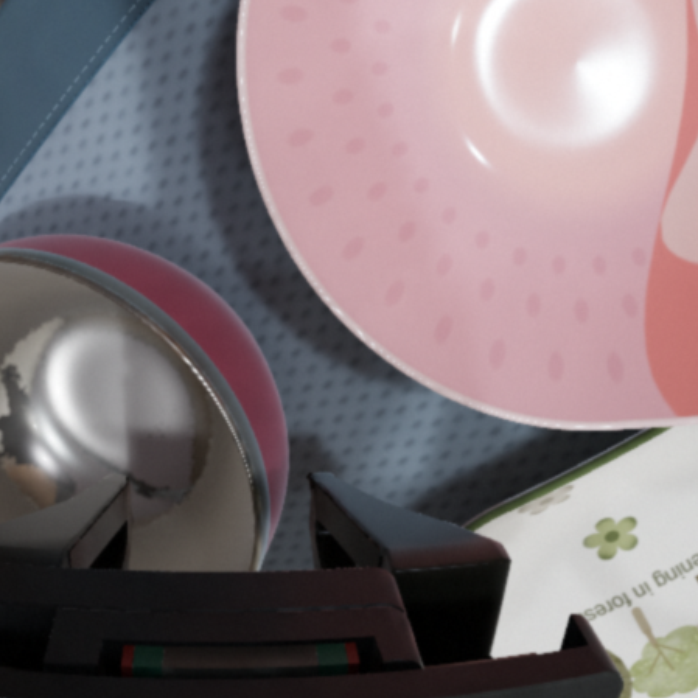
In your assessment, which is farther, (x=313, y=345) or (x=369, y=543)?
(x=313, y=345)

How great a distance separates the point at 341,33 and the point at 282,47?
0.070ft

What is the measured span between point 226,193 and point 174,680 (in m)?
0.15

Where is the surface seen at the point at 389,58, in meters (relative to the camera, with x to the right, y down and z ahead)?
(0.011, -0.067, 0.180)

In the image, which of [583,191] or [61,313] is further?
[61,313]

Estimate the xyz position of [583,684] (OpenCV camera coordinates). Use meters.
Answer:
(0.031, 0.044, 0.096)

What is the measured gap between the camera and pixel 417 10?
17.9cm

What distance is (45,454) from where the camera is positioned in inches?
9.77

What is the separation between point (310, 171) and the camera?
16.2cm

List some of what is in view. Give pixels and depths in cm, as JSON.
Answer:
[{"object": "pink bowl", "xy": [659, 64], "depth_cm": 17.8}]

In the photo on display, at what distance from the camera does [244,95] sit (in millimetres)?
144

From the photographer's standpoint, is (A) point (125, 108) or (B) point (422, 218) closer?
(B) point (422, 218)

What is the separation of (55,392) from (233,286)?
7.0 cm

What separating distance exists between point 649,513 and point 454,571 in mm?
129

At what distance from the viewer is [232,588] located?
108mm

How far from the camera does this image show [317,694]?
0.09 metres

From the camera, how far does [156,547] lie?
24.0 centimetres

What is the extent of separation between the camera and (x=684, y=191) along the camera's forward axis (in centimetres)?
18.3
